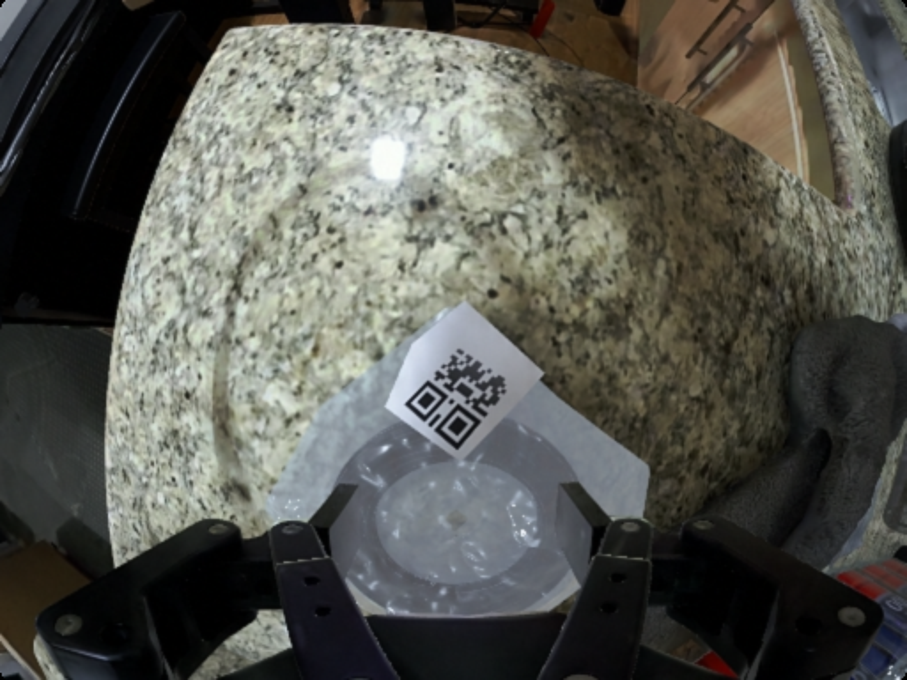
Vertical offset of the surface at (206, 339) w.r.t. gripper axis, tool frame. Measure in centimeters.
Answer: 6.1 centimeters up.
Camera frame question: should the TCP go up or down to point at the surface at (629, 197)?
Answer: Up.
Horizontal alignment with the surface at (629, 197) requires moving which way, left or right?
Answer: Right.
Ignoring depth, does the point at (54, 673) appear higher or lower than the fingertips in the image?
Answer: Lower.
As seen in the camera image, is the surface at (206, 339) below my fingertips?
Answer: No.
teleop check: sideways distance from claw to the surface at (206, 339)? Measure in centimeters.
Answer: 14.7 centimeters to the left.
